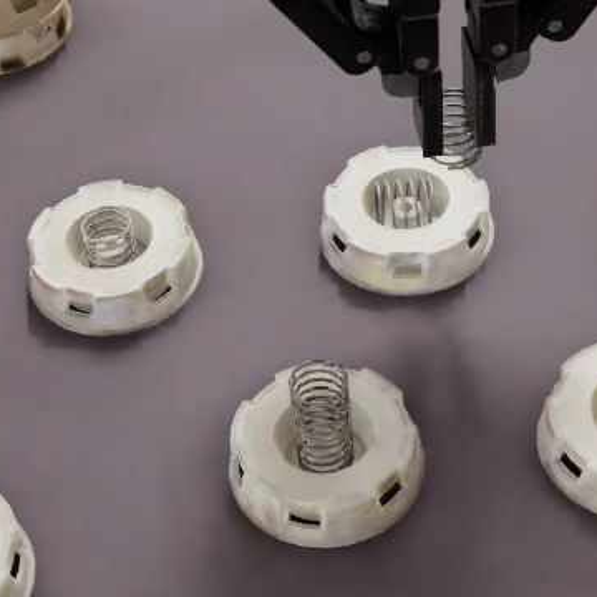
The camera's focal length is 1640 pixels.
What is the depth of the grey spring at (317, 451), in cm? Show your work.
Actual size ≈ 1.9 cm
Edge pixels: (297, 455), (353, 445)
Size in pixels = √((353 − 297)² + (455 − 445)²) = 57 px
Distance = focal length × actual size ÷ size in pixels = 1640 × 1.9 ÷ 57 = 54.7 cm
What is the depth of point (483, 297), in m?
0.598
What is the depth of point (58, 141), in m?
0.672
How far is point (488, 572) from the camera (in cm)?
52.0
